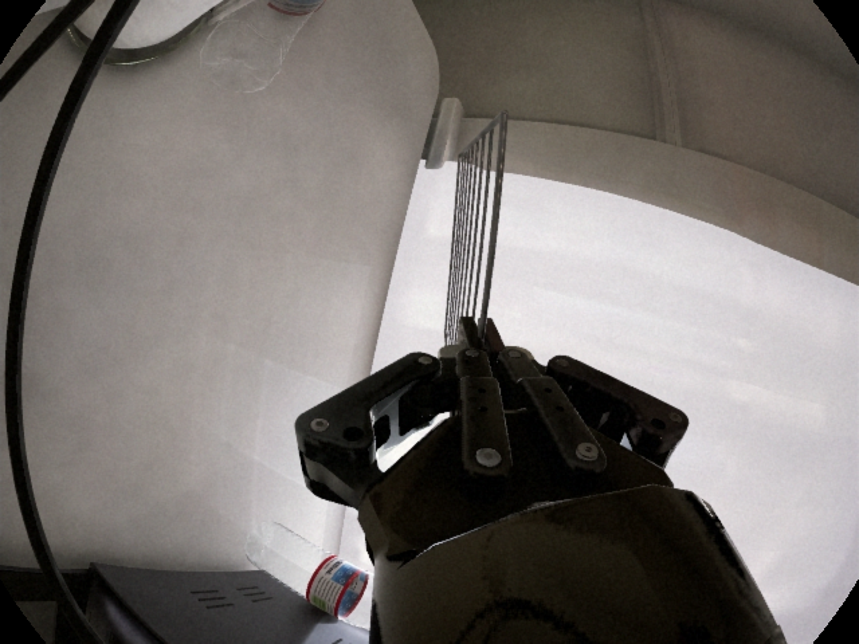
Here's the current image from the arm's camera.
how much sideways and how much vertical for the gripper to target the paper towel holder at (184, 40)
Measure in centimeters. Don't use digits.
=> nineteen centimetres to the left and nineteen centimetres up
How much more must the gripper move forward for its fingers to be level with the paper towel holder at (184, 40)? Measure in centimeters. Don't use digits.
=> five centimetres
